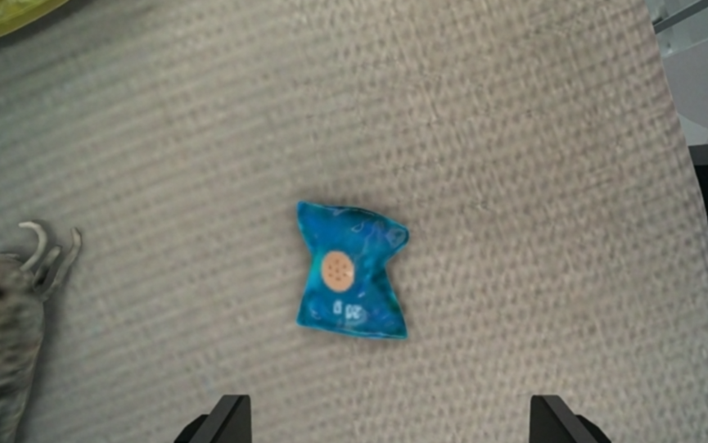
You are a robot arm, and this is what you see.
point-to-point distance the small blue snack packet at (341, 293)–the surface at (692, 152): 554 millimeters
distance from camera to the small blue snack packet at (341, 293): 215 millimeters
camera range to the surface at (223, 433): 94 millimeters
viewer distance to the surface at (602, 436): 90 millimeters
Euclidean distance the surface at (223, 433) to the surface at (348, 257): 126 millimeters
